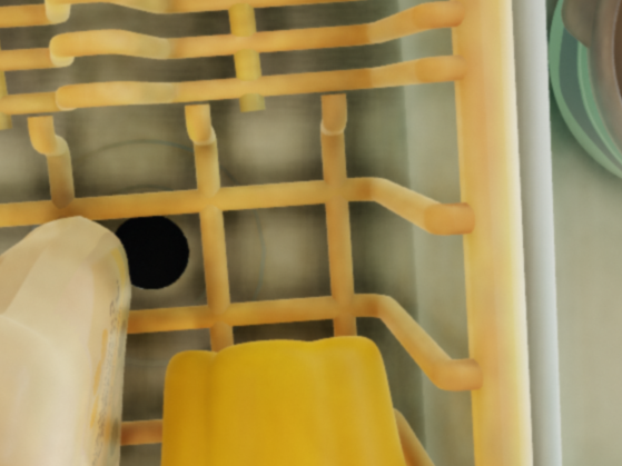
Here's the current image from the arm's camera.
What is the true 3D distance from the cleaning liquid bottle at (x=46, y=398) to the surface at (x=603, y=16)?
a) 2.5 inches b) 4.5 inches c) 1.4 inches
=> b
I'd like the distance from the camera to the cleaning liquid bottle at (x=46, y=398).
a) 2.6 inches b) 1.5 inches c) 4.7 inches
=> c
am i right that the surface at (x=475, y=385) is further from camera than the surface at (x=272, y=171)
a) No b) Yes
=> a
Depth estimate for the surface at (x=603, y=16), please.
a) 3.6 inches b) 2.0 inches c) 1.1 inches d) 6.5 inches
=> d
